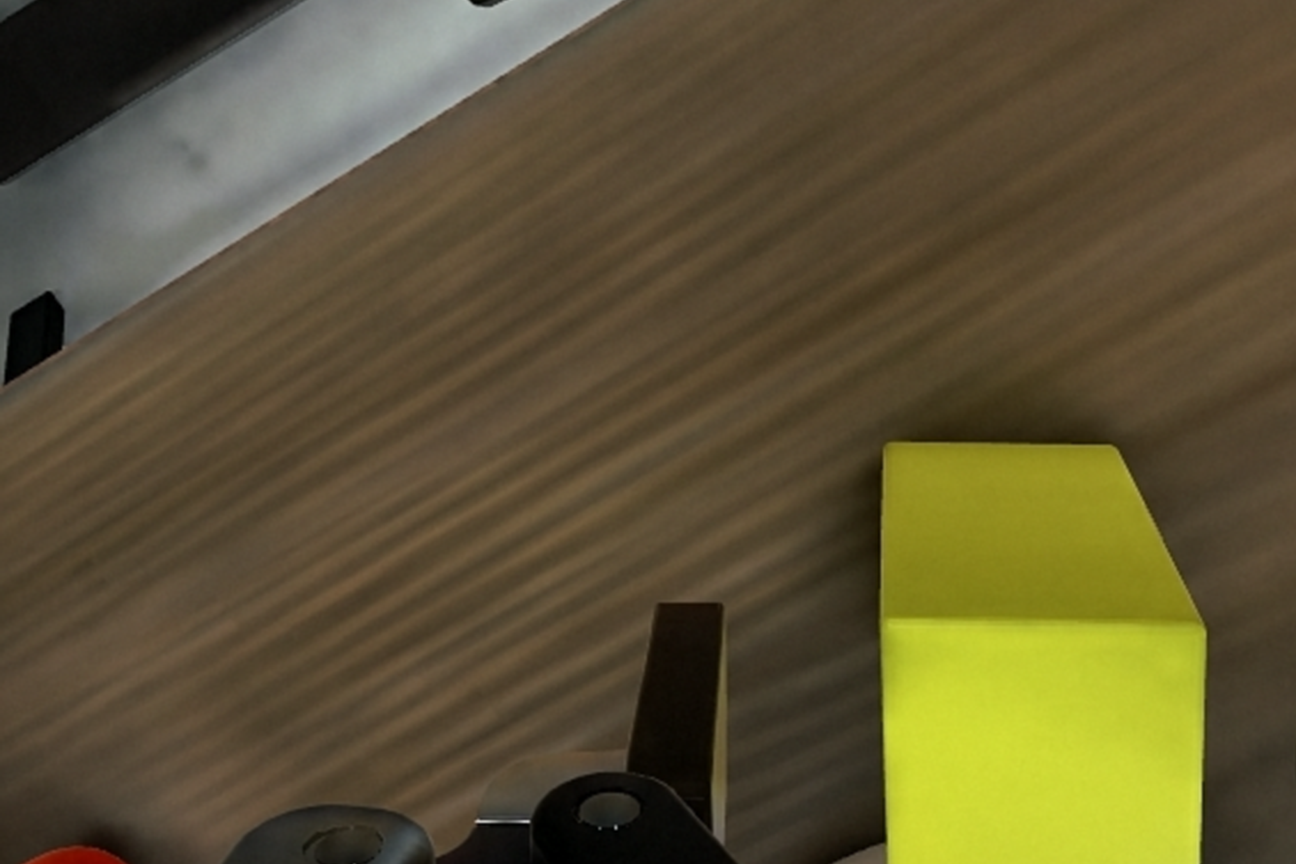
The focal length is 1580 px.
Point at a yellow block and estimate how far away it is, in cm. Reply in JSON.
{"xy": [985, 773], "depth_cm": 15.2}
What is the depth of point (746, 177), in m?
0.201
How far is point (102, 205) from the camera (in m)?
0.916
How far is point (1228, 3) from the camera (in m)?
0.193
